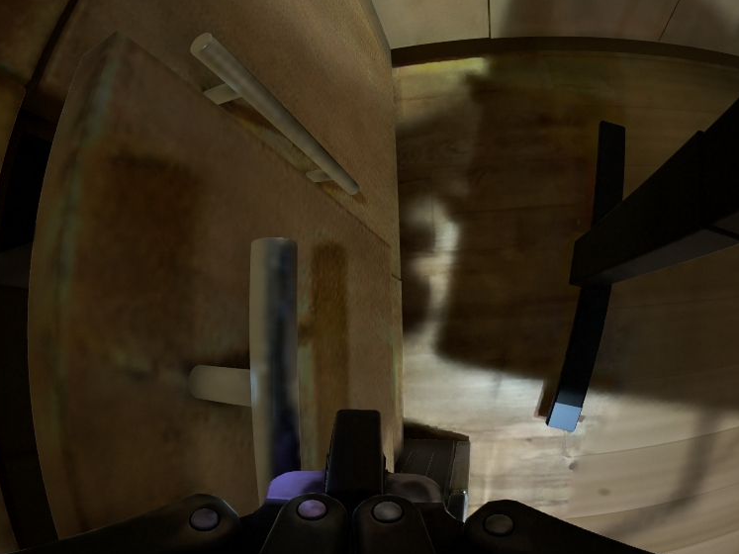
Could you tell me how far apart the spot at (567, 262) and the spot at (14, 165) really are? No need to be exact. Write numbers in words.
seventy-nine centimetres
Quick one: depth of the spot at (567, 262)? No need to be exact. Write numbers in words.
sixty-seven centimetres
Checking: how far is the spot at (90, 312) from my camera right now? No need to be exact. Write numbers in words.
six centimetres
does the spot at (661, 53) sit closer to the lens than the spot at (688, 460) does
nope
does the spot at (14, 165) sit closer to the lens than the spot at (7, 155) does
nope
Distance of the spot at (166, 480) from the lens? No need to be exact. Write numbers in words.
seven centimetres
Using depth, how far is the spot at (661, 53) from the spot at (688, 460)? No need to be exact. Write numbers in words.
ninety-eight centimetres
